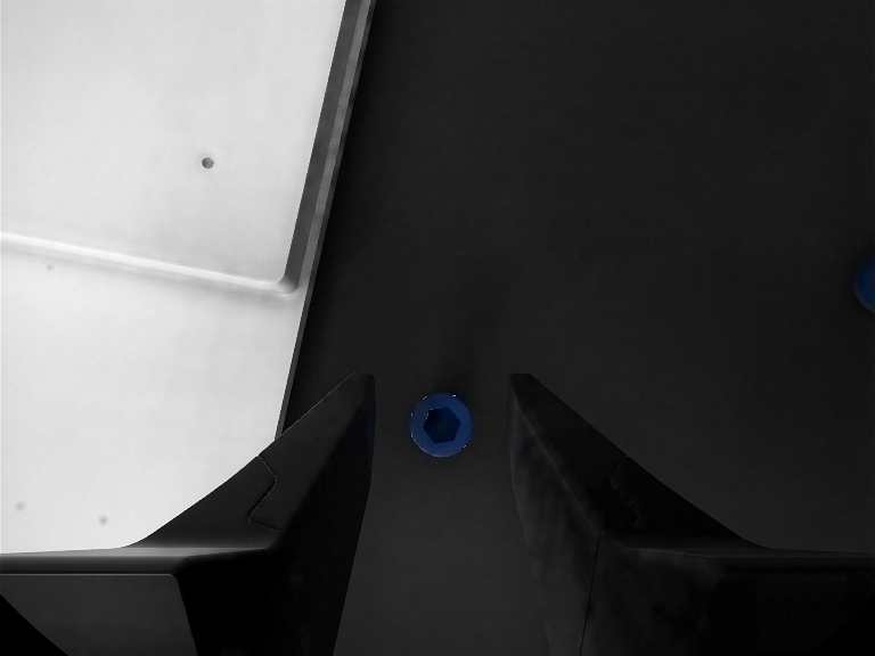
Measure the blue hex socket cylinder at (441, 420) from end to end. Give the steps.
Real size ≈ 1.3 cm
Endpoints: (441, 393), (441, 456)
Size in pixels = 456 − 393 = 63 px
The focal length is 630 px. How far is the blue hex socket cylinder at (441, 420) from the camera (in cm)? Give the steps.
Distance = focal length × real size ÷ size in pixels = 630 × 1.3 ÷ 63 = 13.0 cm
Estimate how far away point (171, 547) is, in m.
0.066
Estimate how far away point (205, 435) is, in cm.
14.8
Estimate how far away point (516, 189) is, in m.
0.162
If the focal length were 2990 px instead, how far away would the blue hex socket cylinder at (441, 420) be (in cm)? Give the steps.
Distance = focal length × real size ÷ size in pixels = 2990 × 1.3 ÷ 63 = 61.7 cm
